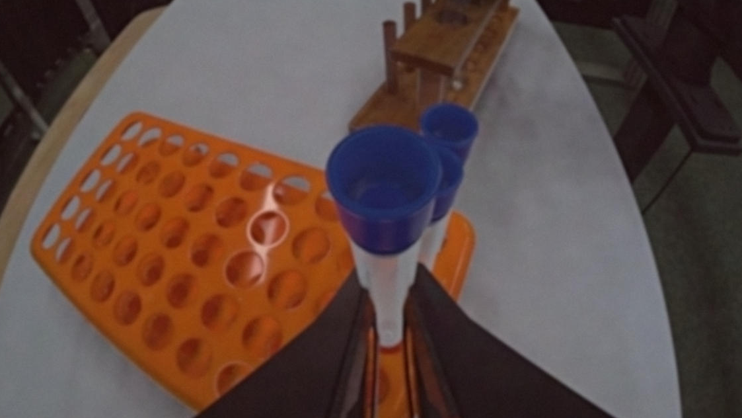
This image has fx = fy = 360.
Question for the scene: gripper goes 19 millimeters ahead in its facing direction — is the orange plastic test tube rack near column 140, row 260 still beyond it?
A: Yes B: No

A

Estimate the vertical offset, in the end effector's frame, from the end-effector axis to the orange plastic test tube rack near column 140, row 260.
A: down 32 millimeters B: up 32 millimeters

A

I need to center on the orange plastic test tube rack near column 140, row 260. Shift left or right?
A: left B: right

A

